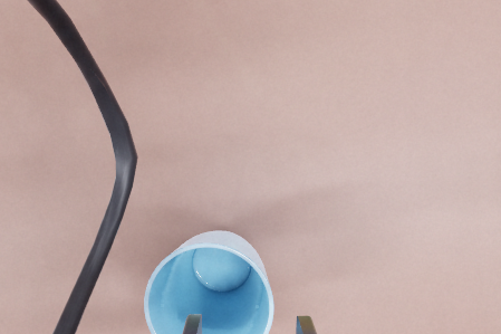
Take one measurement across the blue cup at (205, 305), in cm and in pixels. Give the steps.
Real span ≈ 7.9 cm
Edges: (151, 332), (266, 275)
Span in the image = √((266 - 151)² + (332 - 275)²) = 128 px
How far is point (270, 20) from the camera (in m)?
0.34
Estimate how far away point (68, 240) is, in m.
0.36
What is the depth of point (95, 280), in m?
0.13
